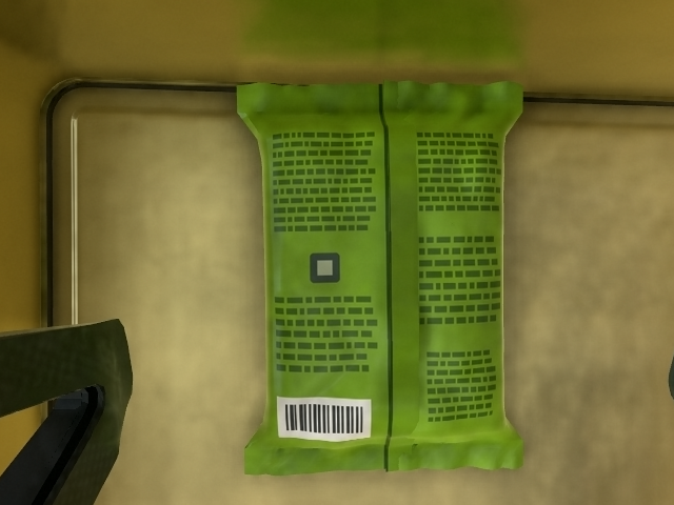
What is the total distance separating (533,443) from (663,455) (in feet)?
0.155

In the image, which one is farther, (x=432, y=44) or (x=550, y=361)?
(x=550, y=361)

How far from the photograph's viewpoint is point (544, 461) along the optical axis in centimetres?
14.2

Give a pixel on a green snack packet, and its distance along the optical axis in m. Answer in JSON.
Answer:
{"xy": [354, 251], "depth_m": 0.113}

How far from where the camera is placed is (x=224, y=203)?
0.453 ft

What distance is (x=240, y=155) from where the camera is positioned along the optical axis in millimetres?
138

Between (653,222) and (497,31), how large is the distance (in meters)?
0.093

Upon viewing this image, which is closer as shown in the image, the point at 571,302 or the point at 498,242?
the point at 498,242

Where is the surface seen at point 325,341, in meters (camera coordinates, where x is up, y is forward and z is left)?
(-0.024, 0.114, 0.003)

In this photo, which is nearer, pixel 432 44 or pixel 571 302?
pixel 432 44

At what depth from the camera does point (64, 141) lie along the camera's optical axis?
0.139 m

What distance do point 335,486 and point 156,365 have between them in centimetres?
7.3

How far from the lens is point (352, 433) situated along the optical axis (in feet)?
0.376

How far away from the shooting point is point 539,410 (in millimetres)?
141

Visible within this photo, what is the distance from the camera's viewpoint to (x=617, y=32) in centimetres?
9.6

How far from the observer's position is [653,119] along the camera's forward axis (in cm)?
14.0

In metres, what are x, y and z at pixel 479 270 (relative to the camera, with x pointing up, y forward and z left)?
(-0.005, 0.114, -0.040)

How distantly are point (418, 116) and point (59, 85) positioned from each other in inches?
4.52
